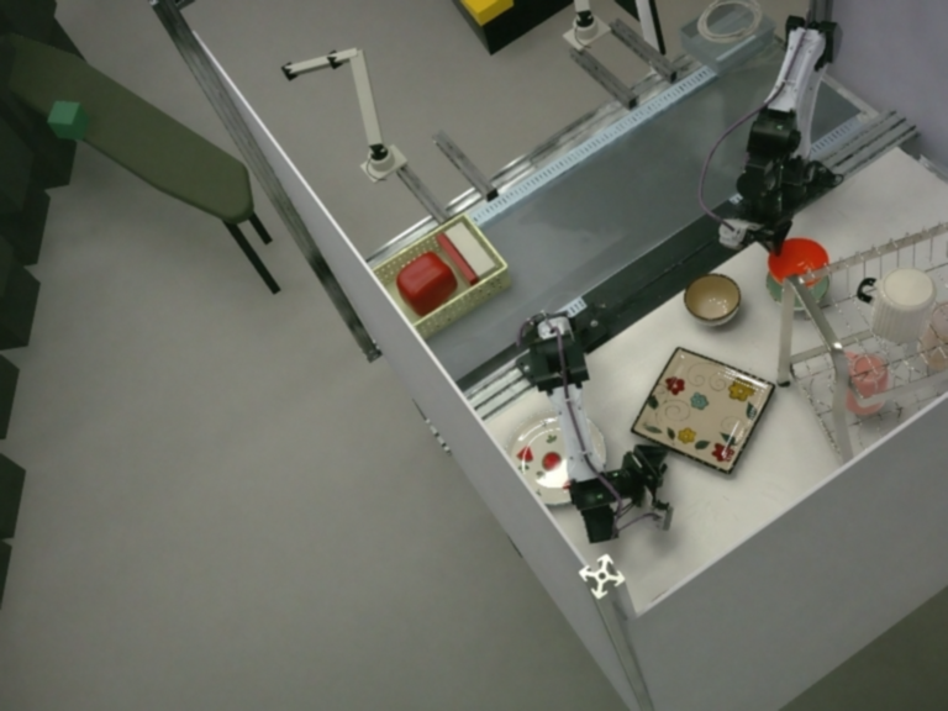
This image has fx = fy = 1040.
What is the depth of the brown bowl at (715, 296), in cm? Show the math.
Actual size ≈ 11.9 cm
Edge pixels: (692, 318), (731, 279)
Size in pixels = √((731 - 692)² + (318 - 279)²) = 55 px
Distance = focal length × actual size / size in pixels = 1040 × 11.9 / 55 = 225.0 cm
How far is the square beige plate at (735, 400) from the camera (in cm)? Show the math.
Actual size ≈ 21.7 cm
Edge pixels: (654, 383), (752, 433)
Size in pixels = √((752 - 654)² + (433 - 383)²) = 110 px
Distance = focal length × actual size / size in pixels = 1040 × 21.7 / 110 = 205.2 cm
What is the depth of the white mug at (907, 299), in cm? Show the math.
Actual size ≈ 11.6 cm
Edge pixels: (871, 318), (936, 286)
Size in pixels = √((936 - 871)² + (318 - 286)²) = 72 px
Distance = focal length × actual size / size in pixels = 1040 × 11.6 / 72 = 167.6 cm
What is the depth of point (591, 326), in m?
2.211
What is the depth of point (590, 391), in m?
2.147
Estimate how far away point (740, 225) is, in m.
1.935
